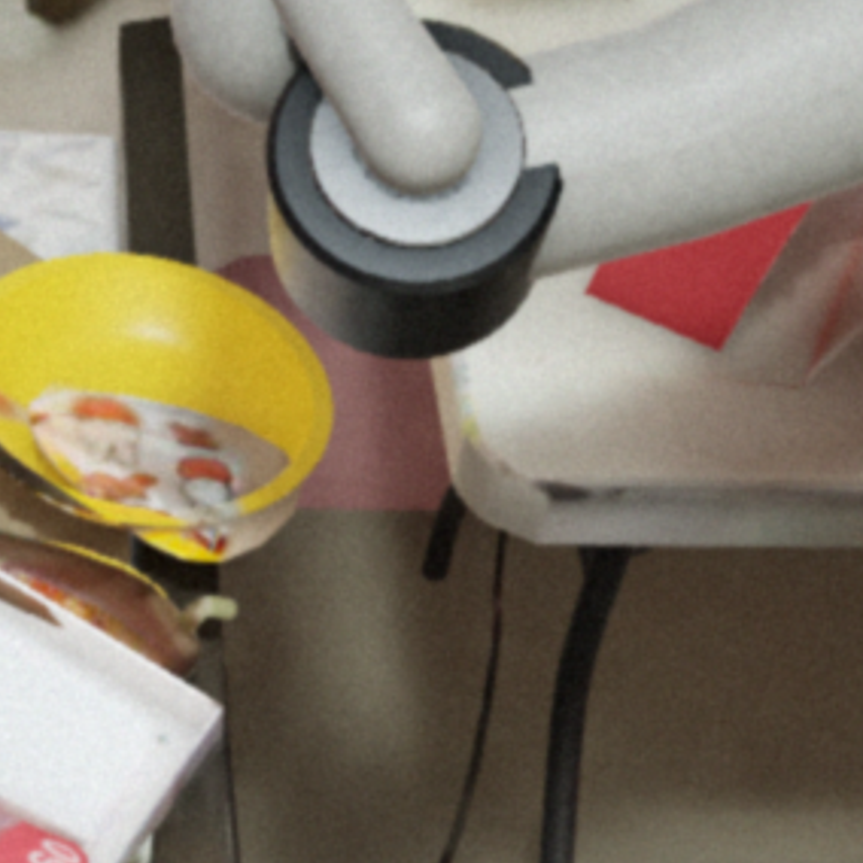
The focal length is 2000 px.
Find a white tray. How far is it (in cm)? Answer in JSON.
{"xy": [95, 746], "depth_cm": 98.0}
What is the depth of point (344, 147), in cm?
57.6
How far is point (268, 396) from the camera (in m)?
1.127
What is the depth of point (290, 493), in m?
1.050
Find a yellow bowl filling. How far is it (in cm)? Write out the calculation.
Location: (174, 457)
Edges: (30, 429), (270, 482)
Size in the image = √((270 - 30)² + (482 - 429)²) = 246 px
Physical size ≈ 12.7 cm
Depth = focal length · physical size / size in the image = 2000 · 12.7 / 246 = 103.3 cm
